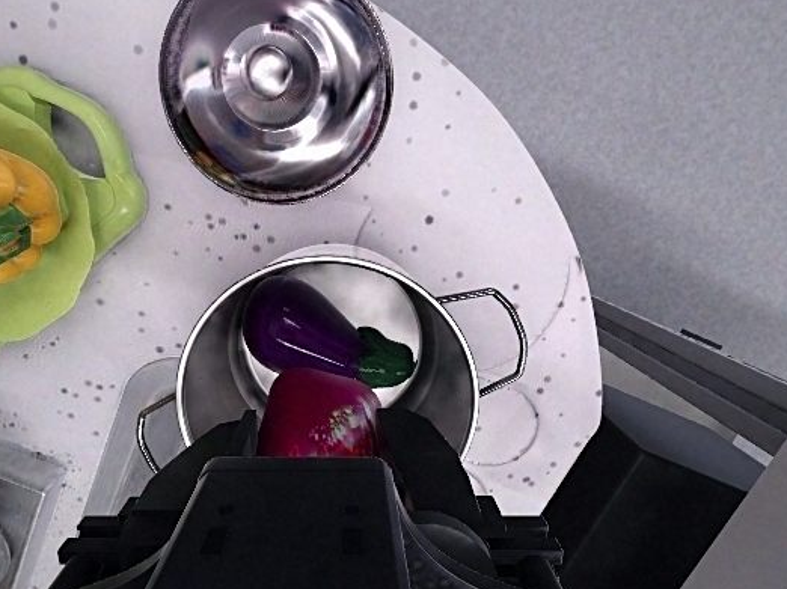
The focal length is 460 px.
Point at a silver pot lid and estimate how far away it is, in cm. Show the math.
Position in the image: (241, 35)
Endpoints: (158, 76), (393, 76)
Size in the image = 393 − 158 = 235 px
Physical size ≈ 9.2 cm
Distance from the camera = focal length × physical size ÷ size in the image = 460 × 9.2 ÷ 235 = 18.0 cm
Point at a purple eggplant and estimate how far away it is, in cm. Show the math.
Position in the image: (315, 326)
Endpoints: (247, 301), (386, 387)
Size in the image = √((386 − 247)² + (387 − 301)²) = 163 px
Physical size ≈ 6.9 cm
Distance from the camera = focal length × physical size ÷ size in the image = 460 × 6.9 ÷ 163 = 19.5 cm
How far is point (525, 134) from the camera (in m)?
0.692
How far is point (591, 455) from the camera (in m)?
0.412
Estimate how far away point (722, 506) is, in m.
0.374
